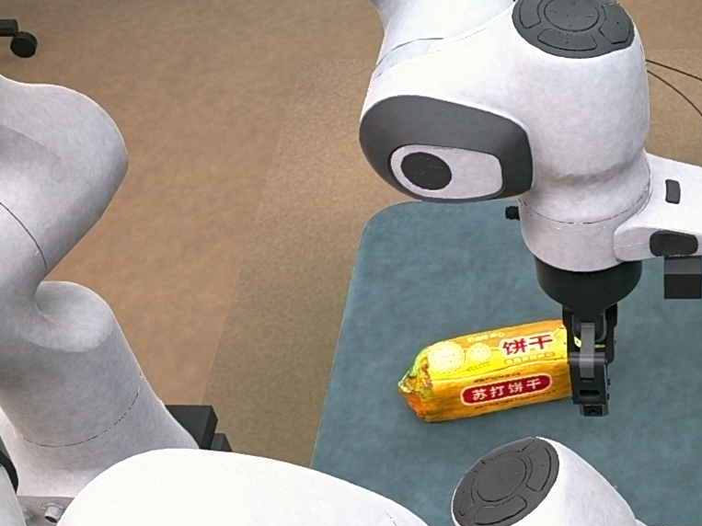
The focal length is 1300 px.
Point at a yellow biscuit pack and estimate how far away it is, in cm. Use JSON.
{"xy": [528, 376], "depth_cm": 116.1}
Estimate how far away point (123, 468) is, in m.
0.445
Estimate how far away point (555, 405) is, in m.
1.194
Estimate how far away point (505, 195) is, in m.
0.797
